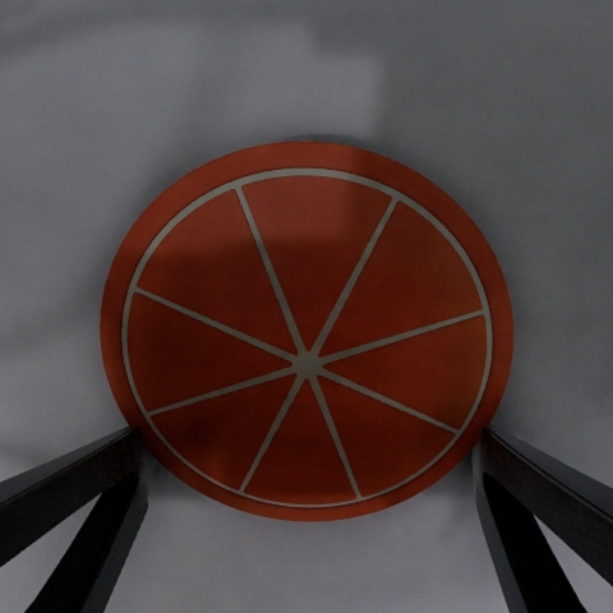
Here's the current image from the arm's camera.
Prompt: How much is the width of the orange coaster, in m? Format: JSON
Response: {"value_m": 0.097}

